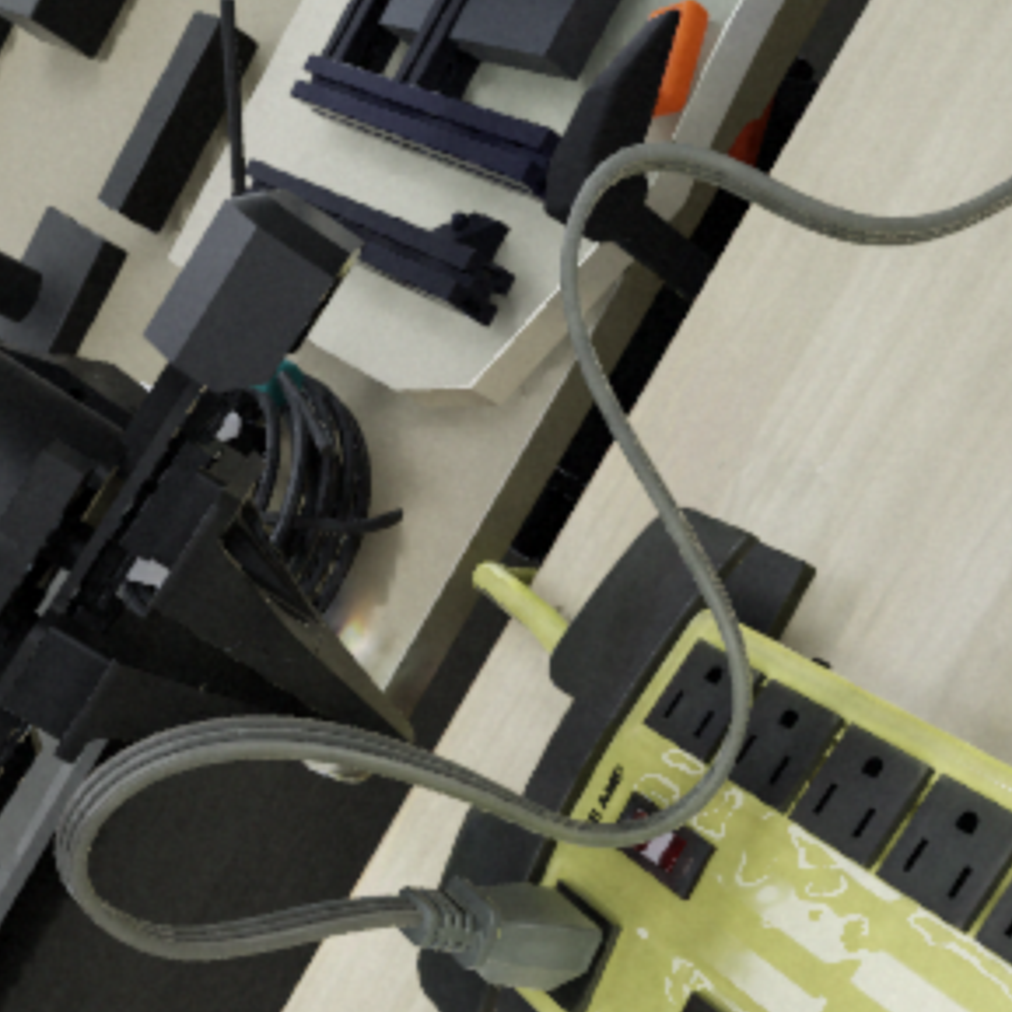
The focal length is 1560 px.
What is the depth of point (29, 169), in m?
1.073
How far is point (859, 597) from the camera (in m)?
0.429
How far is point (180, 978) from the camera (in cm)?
206.6
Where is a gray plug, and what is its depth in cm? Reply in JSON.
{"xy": [548, 940], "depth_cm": 38.6}
